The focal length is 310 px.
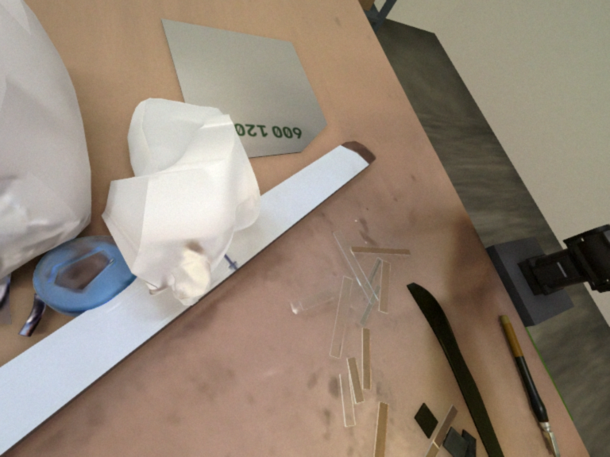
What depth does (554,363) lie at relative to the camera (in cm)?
163.0

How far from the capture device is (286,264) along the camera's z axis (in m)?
0.360

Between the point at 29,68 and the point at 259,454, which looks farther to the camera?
the point at 259,454

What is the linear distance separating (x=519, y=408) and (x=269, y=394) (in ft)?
1.138

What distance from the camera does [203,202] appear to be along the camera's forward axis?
191 millimetres

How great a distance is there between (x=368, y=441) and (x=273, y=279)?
188 millimetres

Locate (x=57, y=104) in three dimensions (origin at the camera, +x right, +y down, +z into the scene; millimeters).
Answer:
(-170, -85, 214)

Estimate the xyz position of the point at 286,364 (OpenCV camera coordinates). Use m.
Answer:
(-0.019, 0.136, 0.312)

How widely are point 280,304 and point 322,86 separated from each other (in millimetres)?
382

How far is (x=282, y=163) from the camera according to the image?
422 mm

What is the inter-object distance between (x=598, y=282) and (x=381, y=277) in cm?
35.3

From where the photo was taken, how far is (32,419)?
206 millimetres

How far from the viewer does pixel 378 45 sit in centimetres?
67.6

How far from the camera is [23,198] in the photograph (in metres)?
0.194

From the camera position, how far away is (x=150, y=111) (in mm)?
310

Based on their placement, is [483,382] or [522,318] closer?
[483,382]

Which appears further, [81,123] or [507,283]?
[507,283]

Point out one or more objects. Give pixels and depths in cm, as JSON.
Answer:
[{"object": "small tan strip", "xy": [353, 376], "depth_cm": 33.3}, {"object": "blue tape measure", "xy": [92, 265], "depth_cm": 25.2}, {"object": "crumpled plastic bag", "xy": [185, 145], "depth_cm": 30.4}, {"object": "grey sheet", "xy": [214, 60], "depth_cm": 44.9}, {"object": "long dark strip", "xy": [492, 449], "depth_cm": 36.5}]
